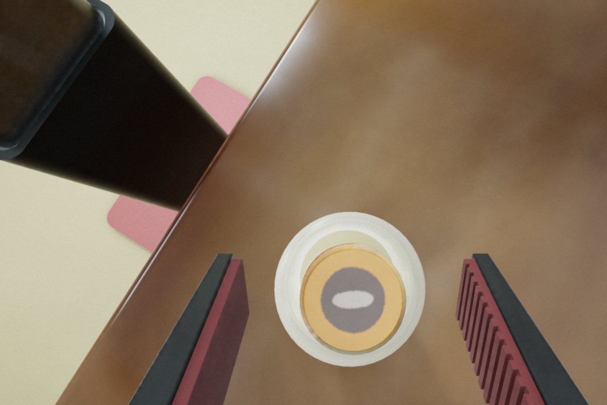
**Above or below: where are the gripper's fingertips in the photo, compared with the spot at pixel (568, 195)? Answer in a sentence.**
The gripper's fingertips appear below the spot at pixel (568, 195) in the photo.

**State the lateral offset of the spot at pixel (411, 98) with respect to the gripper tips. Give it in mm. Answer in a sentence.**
Seen from the wrist camera, the spot at pixel (411, 98) is offset from the fingertips by 55 millimeters right.

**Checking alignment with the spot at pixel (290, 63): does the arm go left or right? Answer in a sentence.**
The spot at pixel (290, 63) is positioned to the gripper's left.

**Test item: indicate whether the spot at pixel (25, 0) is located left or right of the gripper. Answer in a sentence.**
For alignment with the spot at pixel (25, 0), the direction of travel is left.

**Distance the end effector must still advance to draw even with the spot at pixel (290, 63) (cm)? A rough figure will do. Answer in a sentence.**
The approach depth from the fingertips to the spot at pixel (290, 63) is about 27 centimeters.

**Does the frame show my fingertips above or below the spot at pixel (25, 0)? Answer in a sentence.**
In the frame, the fingertips are below the spot at pixel (25, 0).

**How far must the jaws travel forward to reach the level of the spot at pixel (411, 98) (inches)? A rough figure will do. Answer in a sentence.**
The along-axis distance from the fingertips to the spot at pixel (411, 98) works out to 10 inches.

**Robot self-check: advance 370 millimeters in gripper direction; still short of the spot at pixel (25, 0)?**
Nope.

